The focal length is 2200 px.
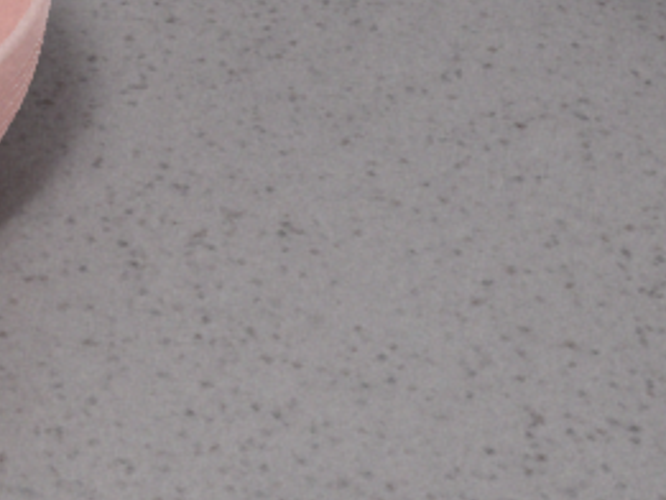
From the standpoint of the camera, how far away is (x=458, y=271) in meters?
0.606

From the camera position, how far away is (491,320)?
1.950ft

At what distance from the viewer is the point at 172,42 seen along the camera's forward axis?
2.174ft

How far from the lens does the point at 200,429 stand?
554mm

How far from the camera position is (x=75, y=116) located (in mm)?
634

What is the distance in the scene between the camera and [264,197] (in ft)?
2.029

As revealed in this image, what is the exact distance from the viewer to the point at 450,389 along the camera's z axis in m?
0.575

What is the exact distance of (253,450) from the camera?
0.552 m

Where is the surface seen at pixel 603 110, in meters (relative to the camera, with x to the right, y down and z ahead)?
(0.080, -0.041, 0.662)

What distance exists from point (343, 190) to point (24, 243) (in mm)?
93

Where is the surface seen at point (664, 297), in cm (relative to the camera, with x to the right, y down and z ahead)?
(9.0, 1.3, 60.9)

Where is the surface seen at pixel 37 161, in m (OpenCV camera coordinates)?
(-0.083, -0.025, 0.618)

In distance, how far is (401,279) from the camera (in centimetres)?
60.2
